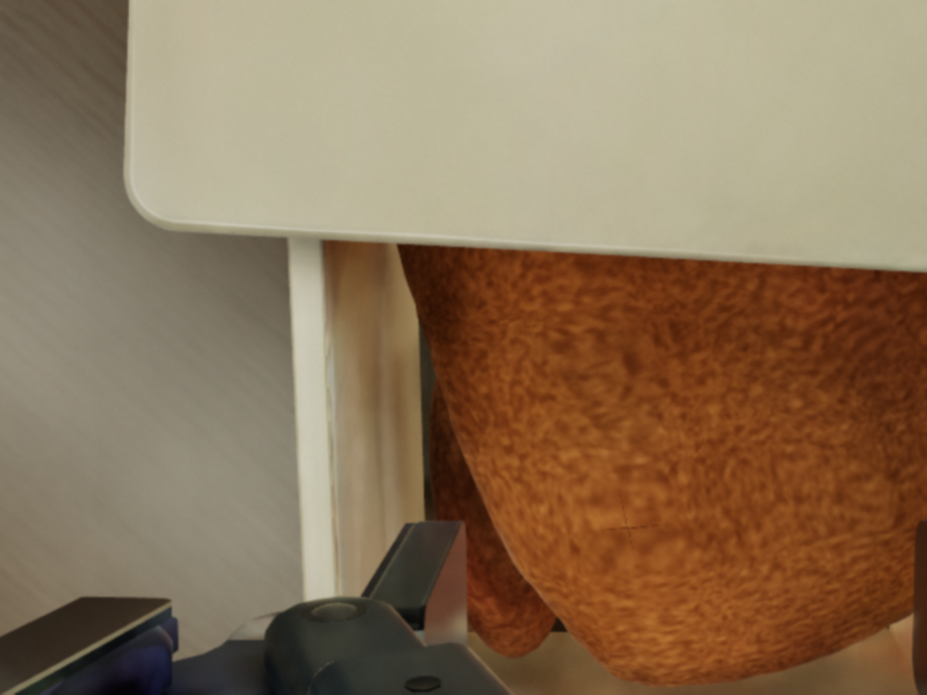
| up/down move to align with pixel column 98, row 228 (tool frame) | 0.05 m up |
| pre-approach fingertip alignment for pixel column 40, row 248 | 0.14 m left, 0.04 m up |
| gripper lateral delta to pixel column 98, row 228 | 0.12 m left |
| remaining fingertip advance to pixel column 40, row 248 | 0.12 m |
